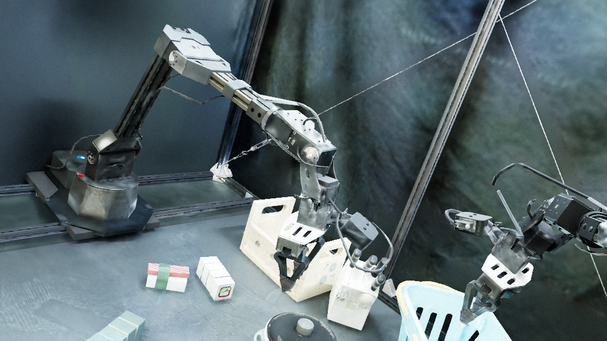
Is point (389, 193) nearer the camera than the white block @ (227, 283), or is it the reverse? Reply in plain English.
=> The white block @ (227, 283) is in front.
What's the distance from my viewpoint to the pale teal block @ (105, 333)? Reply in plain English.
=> It's 0.733 metres away.
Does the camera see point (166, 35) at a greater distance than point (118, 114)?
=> no
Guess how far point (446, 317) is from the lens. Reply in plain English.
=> Maybe 1.038 metres.
